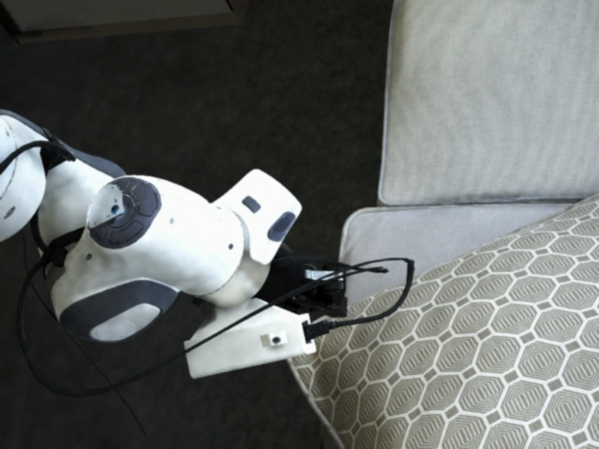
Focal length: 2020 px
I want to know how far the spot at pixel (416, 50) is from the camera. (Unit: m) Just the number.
2.40
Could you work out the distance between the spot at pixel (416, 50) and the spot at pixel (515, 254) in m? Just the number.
0.42
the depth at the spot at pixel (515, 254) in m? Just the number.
2.07
